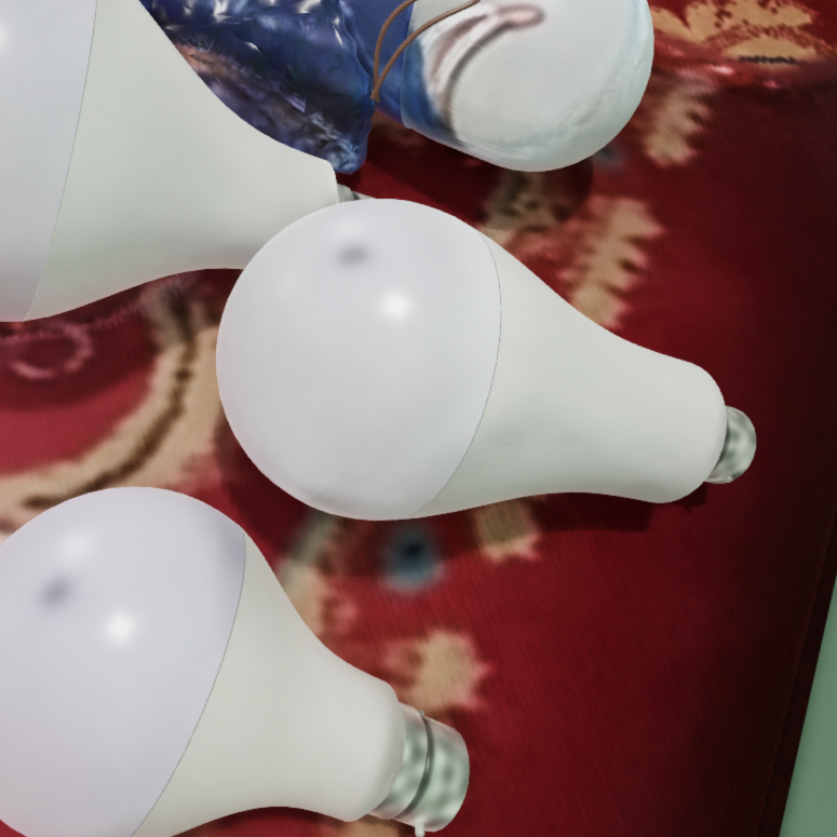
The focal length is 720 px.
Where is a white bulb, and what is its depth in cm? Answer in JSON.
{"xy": [471, 69], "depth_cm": 18.9}
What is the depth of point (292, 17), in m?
0.186
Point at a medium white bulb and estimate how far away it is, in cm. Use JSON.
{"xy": [377, 387], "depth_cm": 12.6}
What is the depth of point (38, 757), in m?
0.102
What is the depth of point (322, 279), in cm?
13.1
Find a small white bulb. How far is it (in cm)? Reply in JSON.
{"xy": [85, 661], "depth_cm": 10.3}
